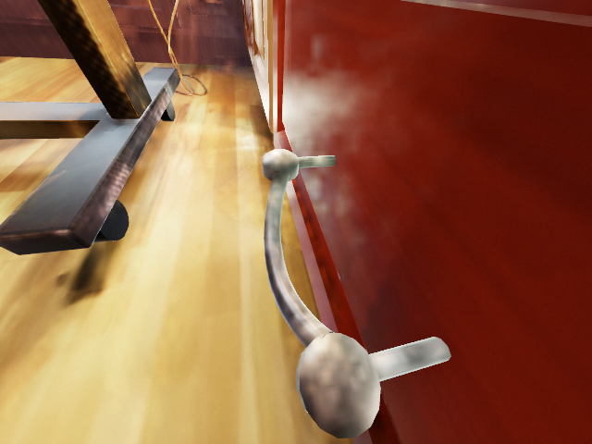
[request] What depth would a depth sensor at the camera report for the spot at 380,368?
A: 4.1 cm B: 8.4 cm
[reply] A
[request] What depth would a depth sensor at the camera report for the spot at 376,227?
A: 3.7 cm B: 6.6 cm C: 2.1 cm
[reply] B
[request] What depth would a depth sensor at the camera report for the spot at 438,379?
A: 6.7 cm B: 3.4 cm C: 4.8 cm
[reply] C
[request] What depth would a depth sensor at the camera report for the spot at 552,31?
A: 2.5 cm B: 1.3 cm
[reply] A
[request] What depth would a depth sensor at the camera report for the spot at 327,252?
A: 7.2 cm B: 13.5 cm C: 25.5 cm D: 3.8 cm
[reply] B
[request] What depth would a depth sensor at the camera report for the spot at 339,74?
A: 13.3 cm B: 7.9 cm
[reply] B
